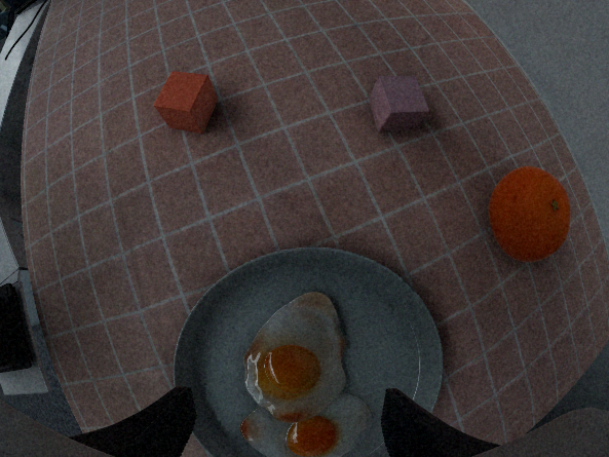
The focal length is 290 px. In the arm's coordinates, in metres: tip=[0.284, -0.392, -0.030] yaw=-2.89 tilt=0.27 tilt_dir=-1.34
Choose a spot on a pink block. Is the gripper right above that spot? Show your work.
Pink block: at (410, 103)
Going straight down, the gripper lands at: (288, 372)
Gap right in the image ≈ 0.089 m
Gap up in the image ≈ 0.183 m
Image right, in the arm's axes = (cos(yaw), sin(yaw)) = (cos(-2.89), sin(-2.89)) = (-0.969, -0.249)
Image up, in the arm's axes = (-sin(yaw), cos(yaw)) = (0.249, -0.969)
Move = gap right · image right + gap up · image up = 0.089 · (-0.969, -0.249) + 0.183 · (0.249, -0.969) = (-0.041, -0.199) m
New position = tip + move = (0.284, -0.392) + (-0.041, -0.199) = (0.243, -0.591) m
Length of the move = √((-0.041)² + (-0.199)²) = 0.203 m
Lined up (within 0.02 m)? 0.203 ≥ 0.02, so no
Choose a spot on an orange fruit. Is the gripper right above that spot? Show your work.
Orange fruit: at (526, 199)
Going straight down, the gripper lands at: (288, 372)
Gap right in the image ≈ 0.168 m
Gap up in the image ≈ 0.107 m
Image right, in the arm's axes = (cos(yaw), sin(yaw)) = (cos(-2.89), sin(-2.89)) = (-0.969, -0.249)
Image up, in the arm's axes = (-sin(yaw), cos(yaw)) = (0.249, -0.969)
Move = gap right · image right + gap up · image up = 0.168 · (-0.969, -0.249) + 0.107 · (0.249, -0.969) = (-0.136, -0.146) m
New position = tip + move = (0.284, -0.392) + (-0.136, -0.146) = (0.148, -0.538) m
Length of the move = √((-0.136)² + (-0.146)²) = 0.200 m
Lined up (within 0.02 m)? 0.200 ≥ 0.02, so no
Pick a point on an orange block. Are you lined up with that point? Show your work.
Orange block: at (194, 96)
Going straight down, the gripper lands at: (288, 372)
Gap right in the image ≈ -0.067 m
Gap up in the image ≈ 0.188 m
Image right, in the arm's axes = (cos(yaw), sin(yaw)) = (cos(-2.89), sin(-2.89)) = (-0.969, -0.249)
Image up, in the arm's axes = (-sin(yaw), cos(yaw)) = (0.249, -0.969)
Move = gap right · image right + gap up · image up = -0.067 · (-0.969, -0.249) + 0.188 · (0.249, -0.969) = (0.112, -0.165) m
New position = tip + move = (0.284, -0.392) + (0.112, -0.165) = (0.396, -0.557) m
Length of the move = √(0.112² + (-0.165)²) = 0.199 m
Lined up (within 0.02 m)? 0.199 ≥ 0.02, so no
